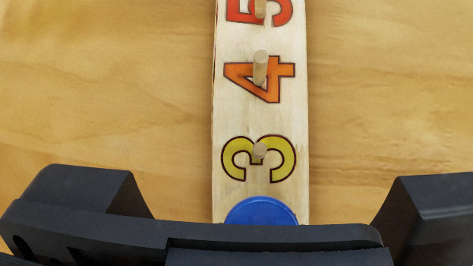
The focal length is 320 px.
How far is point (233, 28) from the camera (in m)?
0.19
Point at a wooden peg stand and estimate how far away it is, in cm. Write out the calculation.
Pixel: (275, 121)
Edge pixels: (212, 93), (307, 92)
Apparent span = √((307 - 212)² + (93 - 92)²) = 95 px
Real span ≈ 5.4 cm
Depth = focal length · real span / apparent span = 320 · 5.4 / 95 = 18.2 cm
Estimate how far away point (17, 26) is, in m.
0.20
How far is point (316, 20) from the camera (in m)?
0.20
